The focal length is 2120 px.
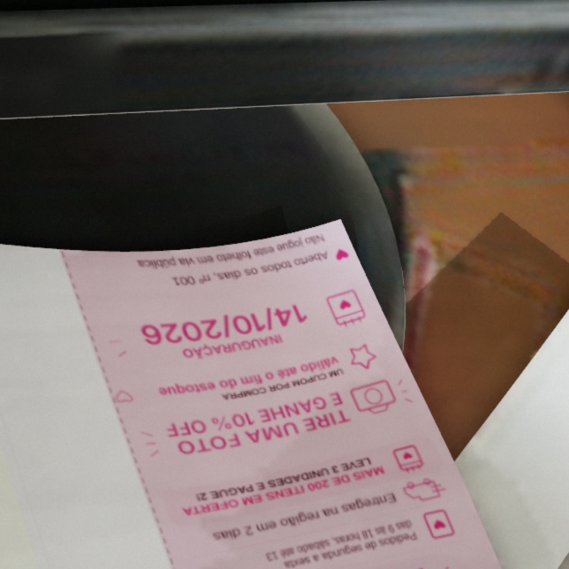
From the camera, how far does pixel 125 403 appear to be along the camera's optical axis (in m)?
0.35

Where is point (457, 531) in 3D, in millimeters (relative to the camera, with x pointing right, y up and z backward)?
(29, -41, -349)

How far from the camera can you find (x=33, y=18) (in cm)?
29.9

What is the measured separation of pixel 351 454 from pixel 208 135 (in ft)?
0.26

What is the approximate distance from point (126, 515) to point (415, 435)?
0.181 ft

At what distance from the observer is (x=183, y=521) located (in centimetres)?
33.5

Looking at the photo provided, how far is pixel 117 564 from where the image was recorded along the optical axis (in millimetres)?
327

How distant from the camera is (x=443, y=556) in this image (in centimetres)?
34.5

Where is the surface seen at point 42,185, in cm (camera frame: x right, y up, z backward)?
(-4.3, 1.8, -37.9)

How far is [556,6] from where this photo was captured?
329 mm

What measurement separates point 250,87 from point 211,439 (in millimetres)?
61

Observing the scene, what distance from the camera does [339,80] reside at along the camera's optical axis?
1.067ft

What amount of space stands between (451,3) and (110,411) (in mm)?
86

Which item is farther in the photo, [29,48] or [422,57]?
[422,57]

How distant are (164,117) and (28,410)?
0.08 metres

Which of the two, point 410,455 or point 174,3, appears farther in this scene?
point 410,455

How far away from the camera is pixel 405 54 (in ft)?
1.06

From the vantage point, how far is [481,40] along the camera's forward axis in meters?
0.33

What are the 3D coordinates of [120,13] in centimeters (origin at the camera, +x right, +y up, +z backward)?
(-2.3, 3.9, -30.4)

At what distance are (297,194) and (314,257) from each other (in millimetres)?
27

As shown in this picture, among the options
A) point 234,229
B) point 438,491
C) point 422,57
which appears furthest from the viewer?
point 234,229

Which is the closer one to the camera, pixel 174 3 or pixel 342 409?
pixel 174 3

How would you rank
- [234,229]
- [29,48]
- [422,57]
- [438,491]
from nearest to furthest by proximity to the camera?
[29,48]
[422,57]
[438,491]
[234,229]
